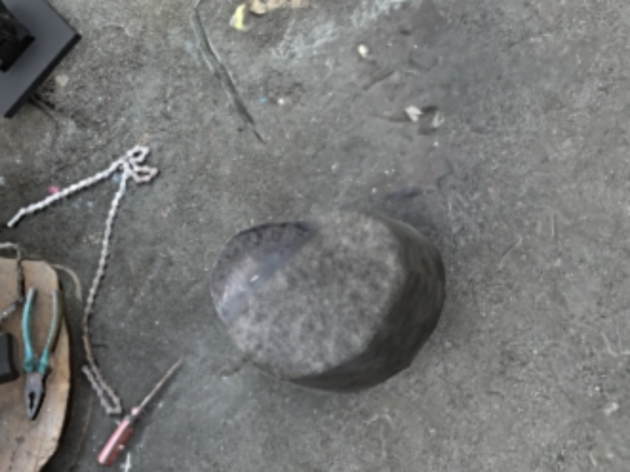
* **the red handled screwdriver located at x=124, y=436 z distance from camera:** 2.95 metres
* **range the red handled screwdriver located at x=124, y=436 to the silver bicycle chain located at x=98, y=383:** 0.08 metres
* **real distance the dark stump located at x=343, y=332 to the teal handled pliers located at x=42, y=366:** 0.42 metres
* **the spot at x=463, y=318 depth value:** 2.84 metres
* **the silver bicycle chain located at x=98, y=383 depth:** 2.99 metres
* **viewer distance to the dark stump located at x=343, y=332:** 2.74 metres
